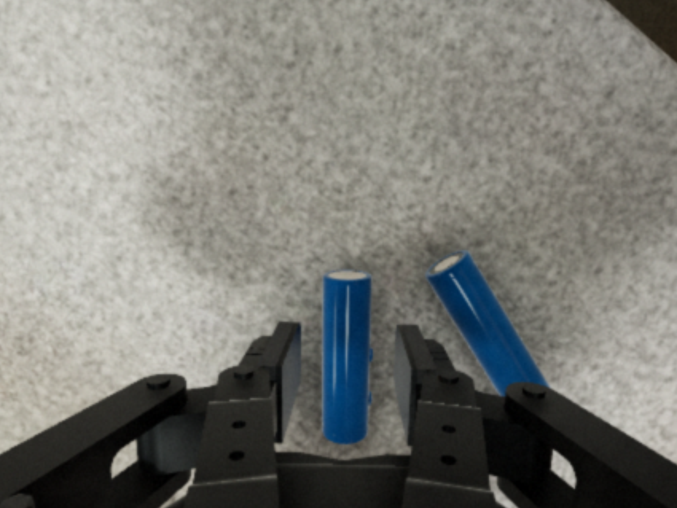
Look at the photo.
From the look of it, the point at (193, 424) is 106 mm from the camera.
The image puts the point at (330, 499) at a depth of 74 mm.
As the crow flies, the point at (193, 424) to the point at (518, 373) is 115 mm.
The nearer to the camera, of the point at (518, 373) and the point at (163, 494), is the point at (163, 494).
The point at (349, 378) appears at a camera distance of 171 mm.
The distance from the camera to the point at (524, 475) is 104 mm.
